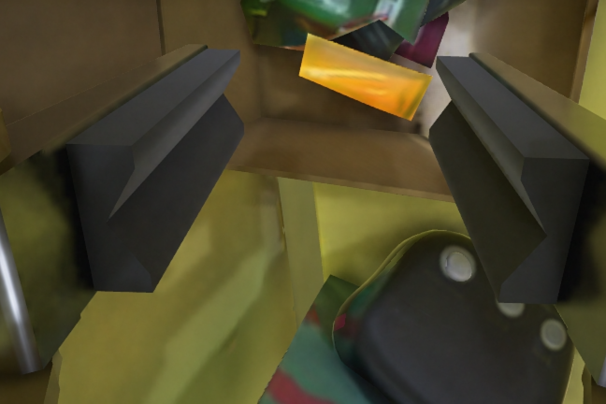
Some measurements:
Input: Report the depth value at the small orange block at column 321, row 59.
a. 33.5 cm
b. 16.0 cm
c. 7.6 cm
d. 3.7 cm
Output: b
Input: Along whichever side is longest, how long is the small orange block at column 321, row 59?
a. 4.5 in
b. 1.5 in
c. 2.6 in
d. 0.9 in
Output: b
